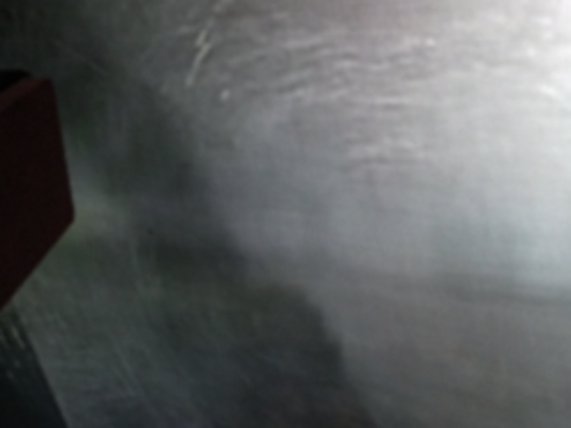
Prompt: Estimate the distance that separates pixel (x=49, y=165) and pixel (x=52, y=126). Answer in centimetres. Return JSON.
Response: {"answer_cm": 0.5}

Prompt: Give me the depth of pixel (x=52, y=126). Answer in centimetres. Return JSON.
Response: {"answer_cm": 9.6}

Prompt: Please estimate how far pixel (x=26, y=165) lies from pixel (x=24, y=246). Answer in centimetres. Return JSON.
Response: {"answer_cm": 0.9}

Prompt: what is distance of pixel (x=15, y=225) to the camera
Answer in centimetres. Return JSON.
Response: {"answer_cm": 8.7}

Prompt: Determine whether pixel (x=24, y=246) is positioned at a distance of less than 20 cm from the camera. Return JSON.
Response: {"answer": true}

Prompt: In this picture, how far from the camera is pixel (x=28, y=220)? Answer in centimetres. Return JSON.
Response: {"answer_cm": 9.1}

